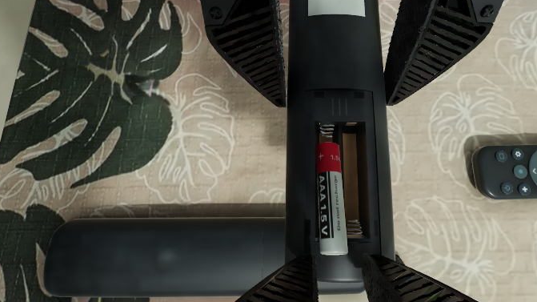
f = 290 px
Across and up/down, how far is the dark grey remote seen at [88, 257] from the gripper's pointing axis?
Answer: 144 millimeters left; 42 millimeters down.
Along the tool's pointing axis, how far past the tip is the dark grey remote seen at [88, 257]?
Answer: 66 millimeters.
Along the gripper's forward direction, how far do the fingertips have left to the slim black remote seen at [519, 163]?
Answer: 97 millimeters.
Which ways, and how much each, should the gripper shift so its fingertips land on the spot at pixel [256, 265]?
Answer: 41 millimeters left; 48 millimeters down; 65 millimeters forward.
